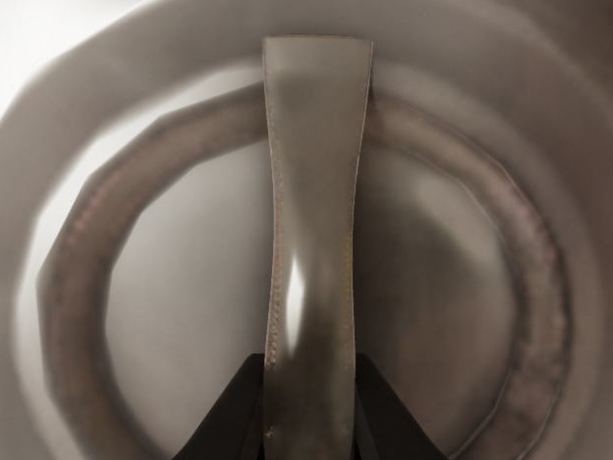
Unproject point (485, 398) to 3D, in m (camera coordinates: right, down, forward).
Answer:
(0.039, 0.036, 0.125)

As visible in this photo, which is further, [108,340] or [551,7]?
[108,340]

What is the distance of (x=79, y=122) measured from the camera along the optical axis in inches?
3.92

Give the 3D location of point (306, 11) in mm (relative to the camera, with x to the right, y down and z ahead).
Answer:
(0, -34, 93)

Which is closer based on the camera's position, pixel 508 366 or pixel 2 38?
pixel 2 38

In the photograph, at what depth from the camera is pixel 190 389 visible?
4.95 inches

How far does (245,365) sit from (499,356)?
0.183ft

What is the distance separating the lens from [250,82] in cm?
9.8

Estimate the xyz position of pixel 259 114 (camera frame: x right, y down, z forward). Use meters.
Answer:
(-0.008, -0.020, 0.104)

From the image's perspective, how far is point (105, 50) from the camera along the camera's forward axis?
0.09 m

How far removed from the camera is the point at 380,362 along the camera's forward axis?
124mm

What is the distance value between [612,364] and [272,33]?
0.290 feet

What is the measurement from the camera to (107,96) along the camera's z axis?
0.322ft

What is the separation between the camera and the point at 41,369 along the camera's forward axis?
11.5 centimetres

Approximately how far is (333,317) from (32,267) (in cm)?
5.7

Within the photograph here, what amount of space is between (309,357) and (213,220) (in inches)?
1.45

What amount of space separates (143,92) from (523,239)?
7.3 cm

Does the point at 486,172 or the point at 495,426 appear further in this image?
the point at 495,426

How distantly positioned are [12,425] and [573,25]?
125mm

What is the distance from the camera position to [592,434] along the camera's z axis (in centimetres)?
11.7

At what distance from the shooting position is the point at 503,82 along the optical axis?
96 mm
